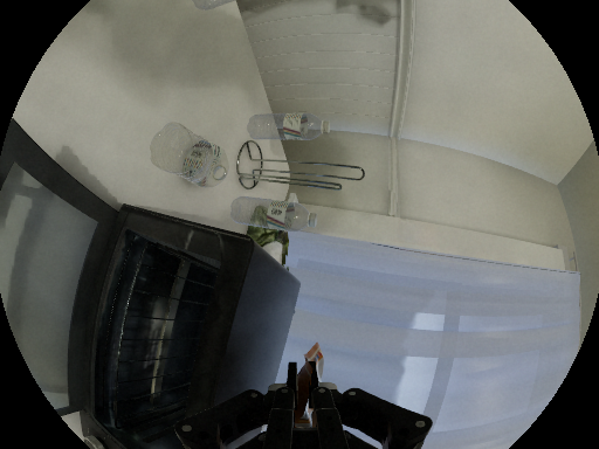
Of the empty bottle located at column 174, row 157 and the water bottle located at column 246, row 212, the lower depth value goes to the empty bottle.
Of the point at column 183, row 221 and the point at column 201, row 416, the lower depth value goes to the point at column 201, row 416.
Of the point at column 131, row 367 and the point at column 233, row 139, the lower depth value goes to the point at column 131, row 367.
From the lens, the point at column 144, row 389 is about 18.9cm away.
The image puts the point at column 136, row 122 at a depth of 19.7cm.
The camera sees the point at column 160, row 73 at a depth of 20.3cm.
